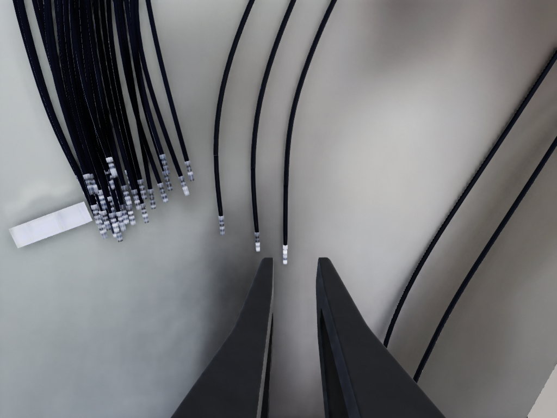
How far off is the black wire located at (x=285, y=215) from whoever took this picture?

15.6 cm

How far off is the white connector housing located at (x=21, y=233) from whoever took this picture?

15.3 cm

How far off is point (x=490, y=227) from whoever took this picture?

15.9 cm

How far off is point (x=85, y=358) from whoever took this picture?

16.8 cm

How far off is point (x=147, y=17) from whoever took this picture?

14.6 cm

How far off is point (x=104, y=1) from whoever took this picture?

14.3 cm

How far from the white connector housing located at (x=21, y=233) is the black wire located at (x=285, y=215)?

9.8 cm

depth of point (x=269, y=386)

11.5 cm

